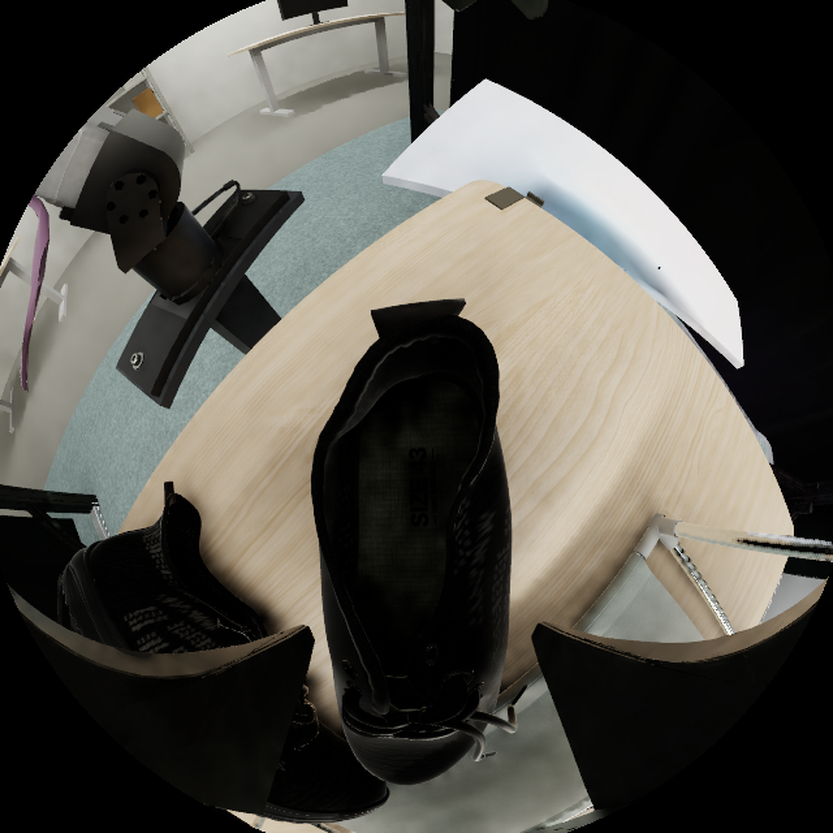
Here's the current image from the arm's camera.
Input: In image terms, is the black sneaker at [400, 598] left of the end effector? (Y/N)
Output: Y
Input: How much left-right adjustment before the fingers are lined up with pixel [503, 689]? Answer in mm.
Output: Right by 58 mm
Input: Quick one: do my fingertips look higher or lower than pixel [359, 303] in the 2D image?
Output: Lower
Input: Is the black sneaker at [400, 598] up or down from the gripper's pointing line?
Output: Down
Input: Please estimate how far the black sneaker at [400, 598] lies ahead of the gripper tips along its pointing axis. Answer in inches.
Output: About 1.8 in
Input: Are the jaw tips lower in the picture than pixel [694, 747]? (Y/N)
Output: N
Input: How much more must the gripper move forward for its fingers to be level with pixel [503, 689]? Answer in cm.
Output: About 2.1 cm
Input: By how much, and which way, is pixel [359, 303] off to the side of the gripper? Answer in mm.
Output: Left by 43 mm
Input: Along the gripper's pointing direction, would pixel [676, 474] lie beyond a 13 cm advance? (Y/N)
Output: N
